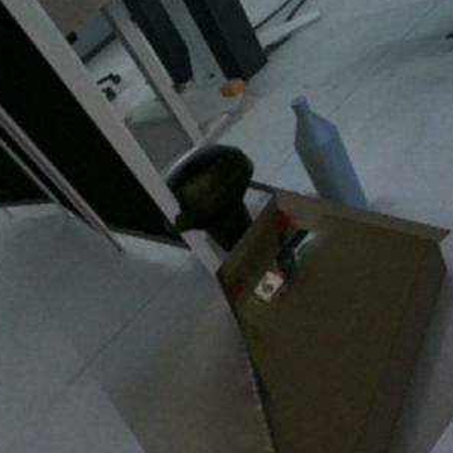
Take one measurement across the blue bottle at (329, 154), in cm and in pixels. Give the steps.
Actual size ≈ 8.1 cm
Endpoints: (304, 166), (345, 148)
Size in pixels = √((345 - 304)² + (166 - 148)²) = 45 px
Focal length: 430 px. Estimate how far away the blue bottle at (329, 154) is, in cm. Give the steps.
Distance from the camera = focal length × actual size / size in pixels = 430 × 8.1 / 45 = 77.4 cm
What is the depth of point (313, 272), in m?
0.742
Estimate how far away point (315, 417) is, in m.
0.566
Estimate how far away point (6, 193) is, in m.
2.134
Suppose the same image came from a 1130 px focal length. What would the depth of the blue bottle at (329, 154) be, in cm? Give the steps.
Distance from the camera = focal length × actual size / size in pixels = 1130 × 8.1 / 45 = 203.4 cm
